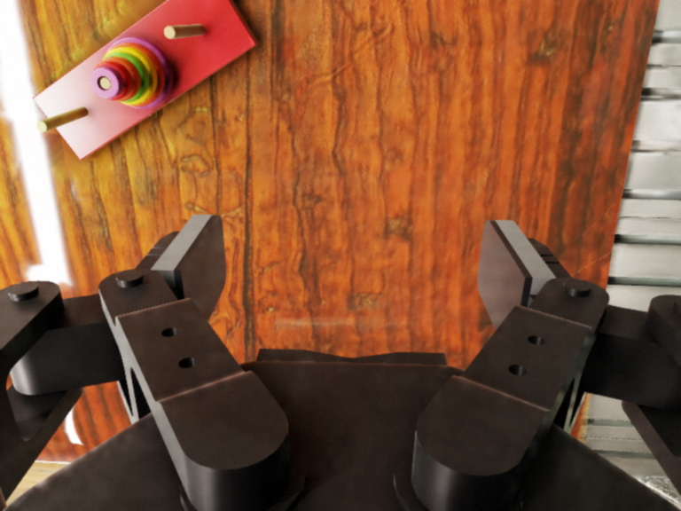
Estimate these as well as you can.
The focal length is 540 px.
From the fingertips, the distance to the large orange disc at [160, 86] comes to 315 mm.
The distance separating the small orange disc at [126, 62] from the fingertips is 300 mm.
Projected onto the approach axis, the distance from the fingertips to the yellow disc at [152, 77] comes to 270 mm.
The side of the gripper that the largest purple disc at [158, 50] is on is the left.
